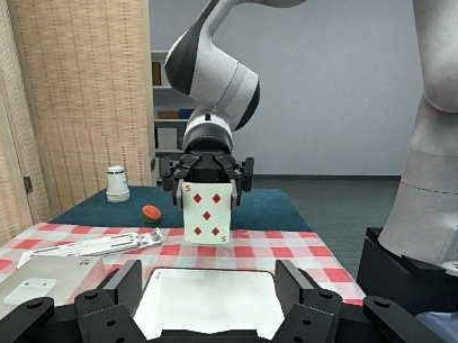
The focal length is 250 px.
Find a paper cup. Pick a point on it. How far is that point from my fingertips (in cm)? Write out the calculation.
Where the fingertips would meet: at (208, 273), depth: about 14.7 cm
Paper cup: at (118, 177), depth: about 82.1 cm
Ahead = object depth - fingertip depth = 82.1 - 14.7 = 67.4 cm
Right of the fingertips: about -30.1 cm
Down from the fingertips: about -8.6 cm
Total distance = sqrt(ahead^2 + right^2 + down^2) = sqrt(67.4^2 + (-30.1)^2 + (-8.6)^2) = 74.3 cm
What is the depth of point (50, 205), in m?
1.089
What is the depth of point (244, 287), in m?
0.420
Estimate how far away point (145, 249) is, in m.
0.546
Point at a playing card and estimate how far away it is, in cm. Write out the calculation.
Pixel: (204, 206)
Opposite edges: (183, 212), (230, 214)
Size in pixels = sqrt((230 - 183)^2 + (214 - 212)^2) = 47 px
Physical size: about 5.6 cm
Distance = focal length * physical size / size in pixels = 250 * 5.6 / 47 = 29.8 cm
